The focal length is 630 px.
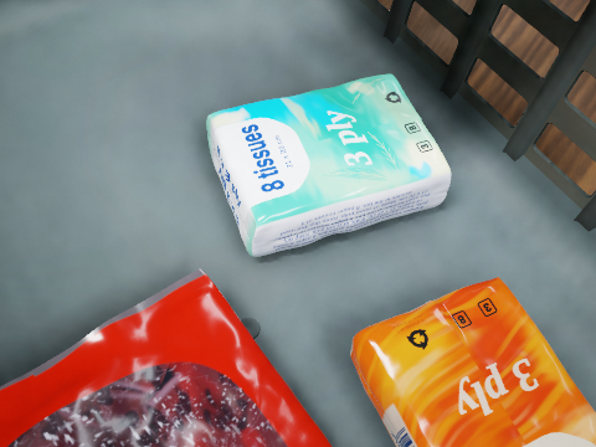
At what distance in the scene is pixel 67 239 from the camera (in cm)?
21.6

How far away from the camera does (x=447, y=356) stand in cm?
17.4

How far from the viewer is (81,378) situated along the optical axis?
0.160 m

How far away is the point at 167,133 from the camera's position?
244 mm

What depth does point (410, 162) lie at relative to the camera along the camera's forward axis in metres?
0.211

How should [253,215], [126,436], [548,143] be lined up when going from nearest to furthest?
[126,436], [253,215], [548,143]

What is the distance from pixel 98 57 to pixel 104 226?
3.28 inches

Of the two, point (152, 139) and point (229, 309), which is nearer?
point (229, 309)

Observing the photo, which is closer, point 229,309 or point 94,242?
point 229,309

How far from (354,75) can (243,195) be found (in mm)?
96

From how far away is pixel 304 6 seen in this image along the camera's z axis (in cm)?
28.8

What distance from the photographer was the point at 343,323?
20.6cm

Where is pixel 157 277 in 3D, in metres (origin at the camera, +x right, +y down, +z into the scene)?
(-0.047, 0.018, 0.210)

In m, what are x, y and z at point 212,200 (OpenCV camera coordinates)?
(-0.031, -0.008, 0.229)

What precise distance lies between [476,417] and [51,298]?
13.4 centimetres

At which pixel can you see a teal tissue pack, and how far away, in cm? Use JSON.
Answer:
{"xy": [292, 148], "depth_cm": 21.1}

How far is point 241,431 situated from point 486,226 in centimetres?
11.9

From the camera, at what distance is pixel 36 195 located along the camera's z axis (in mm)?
225
